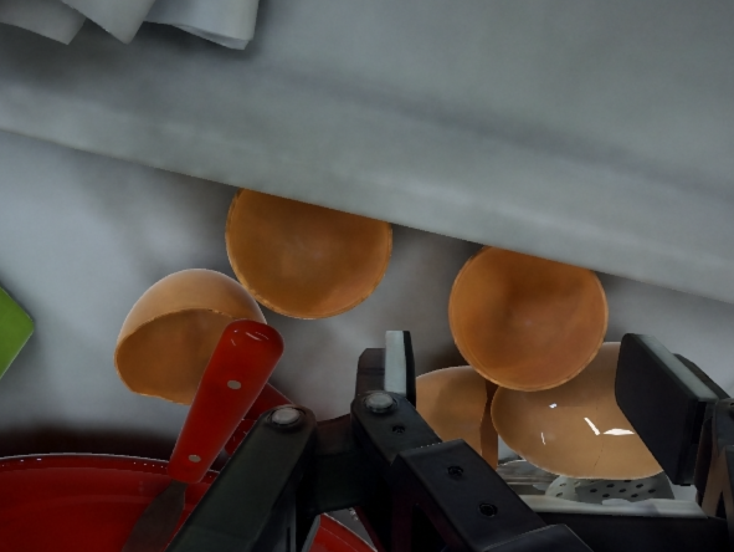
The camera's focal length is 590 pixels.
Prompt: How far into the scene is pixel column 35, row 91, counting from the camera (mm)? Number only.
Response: 126

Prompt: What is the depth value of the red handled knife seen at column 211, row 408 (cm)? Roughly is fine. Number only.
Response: 17

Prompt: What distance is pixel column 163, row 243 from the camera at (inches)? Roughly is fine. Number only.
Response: 7

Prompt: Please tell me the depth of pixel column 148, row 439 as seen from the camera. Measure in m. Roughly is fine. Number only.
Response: 0.23

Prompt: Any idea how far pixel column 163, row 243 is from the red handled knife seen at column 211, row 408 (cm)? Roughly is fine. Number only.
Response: 5

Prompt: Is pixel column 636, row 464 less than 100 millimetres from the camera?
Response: no

